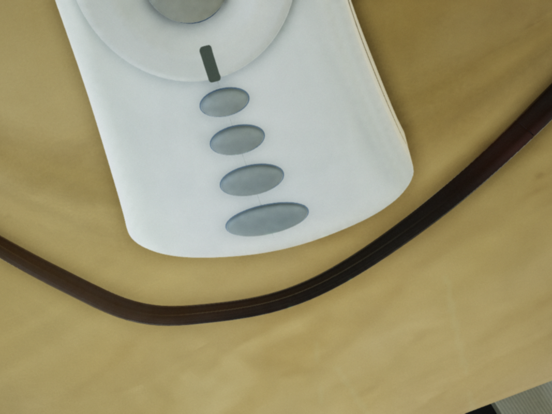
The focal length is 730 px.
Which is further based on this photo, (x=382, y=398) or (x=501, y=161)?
(x=382, y=398)

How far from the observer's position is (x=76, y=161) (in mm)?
174

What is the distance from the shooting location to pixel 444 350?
8.48 inches

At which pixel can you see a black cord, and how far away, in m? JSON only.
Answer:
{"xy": [503, 152], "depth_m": 0.154}

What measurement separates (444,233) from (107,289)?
9.1 centimetres

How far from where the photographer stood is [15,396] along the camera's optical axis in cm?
22.5

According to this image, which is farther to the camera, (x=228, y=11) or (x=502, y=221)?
(x=502, y=221)

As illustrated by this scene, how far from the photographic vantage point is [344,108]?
131 mm

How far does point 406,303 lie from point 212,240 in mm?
75

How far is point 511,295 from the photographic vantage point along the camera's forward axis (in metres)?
0.202

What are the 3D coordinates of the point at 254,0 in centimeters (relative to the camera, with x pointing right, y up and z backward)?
(-0.3, 3.3, -11.5)

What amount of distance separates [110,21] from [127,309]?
7.5 cm

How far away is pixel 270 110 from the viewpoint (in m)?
0.129

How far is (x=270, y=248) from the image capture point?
0.155 metres

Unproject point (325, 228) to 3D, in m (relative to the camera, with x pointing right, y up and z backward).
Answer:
(0.010, -0.004, -0.151)

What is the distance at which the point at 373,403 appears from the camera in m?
0.229

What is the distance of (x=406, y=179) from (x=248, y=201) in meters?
0.032

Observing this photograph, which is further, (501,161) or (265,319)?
(265,319)
